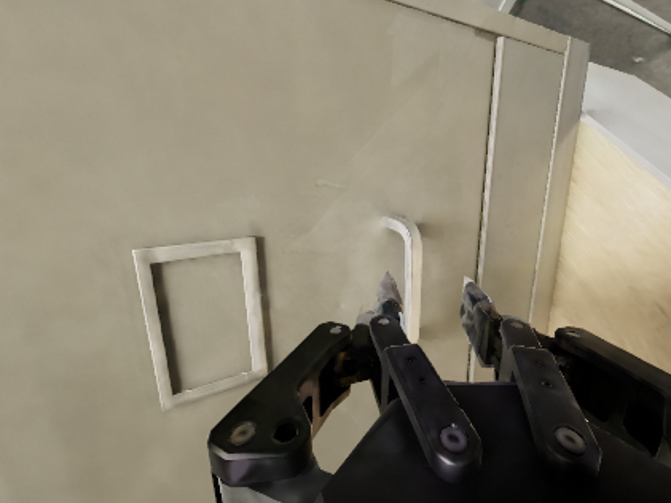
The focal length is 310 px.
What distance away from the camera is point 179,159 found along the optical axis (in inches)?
6.03

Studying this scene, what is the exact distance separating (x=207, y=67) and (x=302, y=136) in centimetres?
5.2

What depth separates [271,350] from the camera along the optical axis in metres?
0.197

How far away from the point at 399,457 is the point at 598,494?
4.0 cm

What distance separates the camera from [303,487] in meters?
0.073

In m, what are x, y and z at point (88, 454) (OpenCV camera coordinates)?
(-0.116, 0.098, 0.172)

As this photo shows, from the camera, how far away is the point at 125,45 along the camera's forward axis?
13.5 cm

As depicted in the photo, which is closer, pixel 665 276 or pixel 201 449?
pixel 201 449

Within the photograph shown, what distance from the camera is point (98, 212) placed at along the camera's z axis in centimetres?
14.7

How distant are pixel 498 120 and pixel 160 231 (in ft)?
0.789

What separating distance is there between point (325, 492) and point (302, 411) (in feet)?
0.065

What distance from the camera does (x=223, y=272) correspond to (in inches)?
6.86

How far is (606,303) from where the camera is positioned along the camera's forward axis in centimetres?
27.1

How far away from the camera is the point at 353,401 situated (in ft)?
0.771

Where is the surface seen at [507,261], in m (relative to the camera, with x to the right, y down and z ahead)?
(0.165, 0.009, 0.271)

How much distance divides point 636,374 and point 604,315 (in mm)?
261

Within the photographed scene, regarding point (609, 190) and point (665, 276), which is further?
point (609, 190)

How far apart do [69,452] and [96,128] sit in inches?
5.96

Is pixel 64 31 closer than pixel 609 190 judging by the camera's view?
Yes

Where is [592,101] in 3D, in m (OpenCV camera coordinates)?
(0.398, -0.232, 0.414)

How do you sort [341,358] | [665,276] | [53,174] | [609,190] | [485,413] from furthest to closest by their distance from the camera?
[609,190]
[665,276]
[53,174]
[341,358]
[485,413]

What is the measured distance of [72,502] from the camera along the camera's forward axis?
0.175m

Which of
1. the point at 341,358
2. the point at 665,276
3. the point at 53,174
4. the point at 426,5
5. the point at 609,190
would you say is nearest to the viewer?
the point at 341,358
